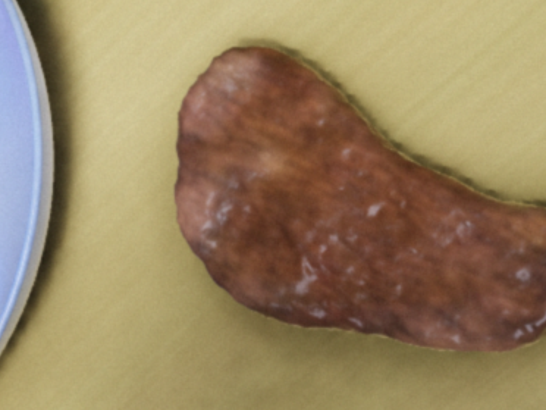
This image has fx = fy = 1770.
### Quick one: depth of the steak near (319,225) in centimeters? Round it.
Approx. 49 centimeters.

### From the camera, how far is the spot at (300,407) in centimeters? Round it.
Approx. 51 centimeters.

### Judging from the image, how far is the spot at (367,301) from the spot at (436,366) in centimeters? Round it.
Approx. 3 centimeters.

